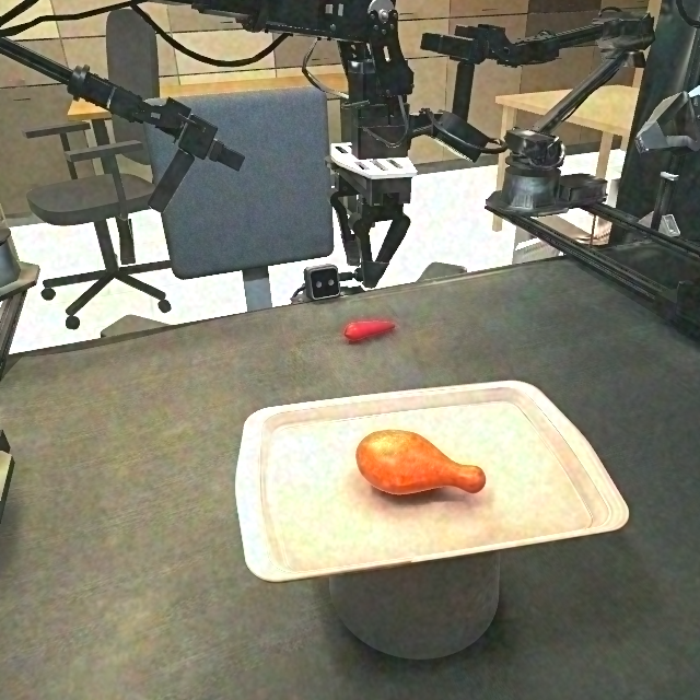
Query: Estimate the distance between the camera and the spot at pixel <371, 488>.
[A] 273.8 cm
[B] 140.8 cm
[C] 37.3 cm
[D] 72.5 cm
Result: [C]
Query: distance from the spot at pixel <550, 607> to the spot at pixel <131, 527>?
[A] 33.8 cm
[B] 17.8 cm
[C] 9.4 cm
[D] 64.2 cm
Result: [A]
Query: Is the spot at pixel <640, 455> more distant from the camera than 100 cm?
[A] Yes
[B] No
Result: [B]
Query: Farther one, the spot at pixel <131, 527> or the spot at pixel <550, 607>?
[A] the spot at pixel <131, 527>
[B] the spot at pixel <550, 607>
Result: [A]
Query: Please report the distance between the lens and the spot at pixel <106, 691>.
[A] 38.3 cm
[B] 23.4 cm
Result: [A]
